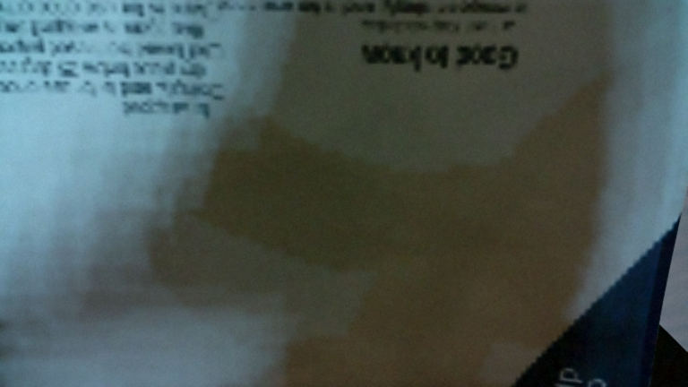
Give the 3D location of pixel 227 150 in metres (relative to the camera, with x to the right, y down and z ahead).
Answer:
(-0.011, -0.004, 0.074)

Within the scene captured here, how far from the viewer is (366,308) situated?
0.261 feet

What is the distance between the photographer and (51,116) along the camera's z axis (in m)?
0.074

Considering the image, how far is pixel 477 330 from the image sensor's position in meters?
0.078

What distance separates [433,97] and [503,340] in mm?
25

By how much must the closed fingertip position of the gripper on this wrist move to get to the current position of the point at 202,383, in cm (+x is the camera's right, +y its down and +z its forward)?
(-0.7, 0.2, -1.3)

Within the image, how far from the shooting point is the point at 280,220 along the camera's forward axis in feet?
0.252

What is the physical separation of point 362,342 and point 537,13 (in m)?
0.036

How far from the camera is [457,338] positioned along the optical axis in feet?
0.258

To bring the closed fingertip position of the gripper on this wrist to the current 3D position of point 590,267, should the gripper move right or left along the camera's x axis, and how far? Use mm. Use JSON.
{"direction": "right", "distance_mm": 30}

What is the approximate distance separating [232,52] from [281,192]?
0.014m

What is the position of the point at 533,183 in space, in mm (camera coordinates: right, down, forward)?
(17, -1, 72)

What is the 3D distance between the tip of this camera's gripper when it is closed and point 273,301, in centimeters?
1.8

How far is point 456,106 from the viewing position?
71mm

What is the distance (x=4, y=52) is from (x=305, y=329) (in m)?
0.038

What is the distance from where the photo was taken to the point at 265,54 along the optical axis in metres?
0.071

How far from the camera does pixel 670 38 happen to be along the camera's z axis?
0.219 feet

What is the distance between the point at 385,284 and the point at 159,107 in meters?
0.027

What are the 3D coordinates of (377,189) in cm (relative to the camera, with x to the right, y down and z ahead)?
(0.3, 0.0, 7.5)

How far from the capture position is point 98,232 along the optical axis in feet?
0.256
